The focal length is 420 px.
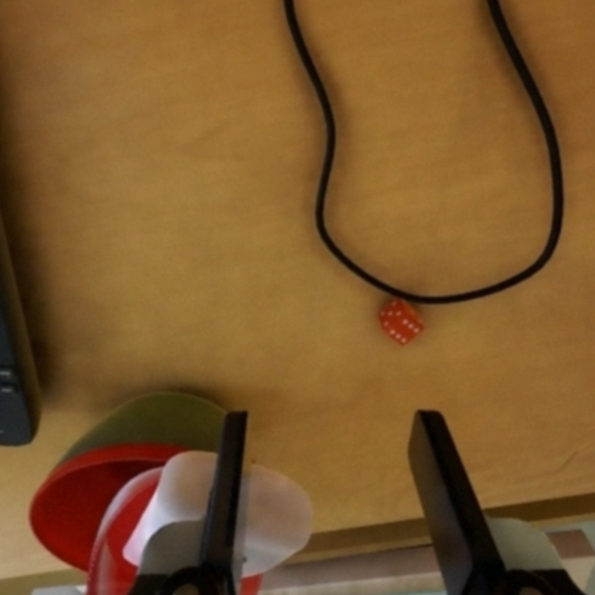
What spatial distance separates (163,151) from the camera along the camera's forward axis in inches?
6.54

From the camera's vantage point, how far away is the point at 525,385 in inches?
10.19

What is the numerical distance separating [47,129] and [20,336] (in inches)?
3.77

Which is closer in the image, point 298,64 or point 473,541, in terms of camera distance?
point 473,541

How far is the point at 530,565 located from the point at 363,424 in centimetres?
18.6

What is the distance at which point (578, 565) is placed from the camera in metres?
0.465

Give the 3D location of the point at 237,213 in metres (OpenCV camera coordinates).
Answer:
(-0.027, -0.039, 0.184)

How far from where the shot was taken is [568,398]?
0.878 ft

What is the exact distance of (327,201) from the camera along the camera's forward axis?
0.183 meters

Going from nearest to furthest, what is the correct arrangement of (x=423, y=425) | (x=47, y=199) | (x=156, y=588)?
(x=156, y=588)
(x=423, y=425)
(x=47, y=199)

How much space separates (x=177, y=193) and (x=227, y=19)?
0.071m

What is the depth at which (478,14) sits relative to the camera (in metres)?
0.143

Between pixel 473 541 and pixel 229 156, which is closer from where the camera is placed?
pixel 473 541

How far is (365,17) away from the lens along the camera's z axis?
0.465ft

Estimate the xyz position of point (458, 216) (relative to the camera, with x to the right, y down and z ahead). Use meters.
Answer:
(0.074, -0.038, 0.190)

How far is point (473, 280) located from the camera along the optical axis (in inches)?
8.33

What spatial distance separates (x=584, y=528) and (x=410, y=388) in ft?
4.077
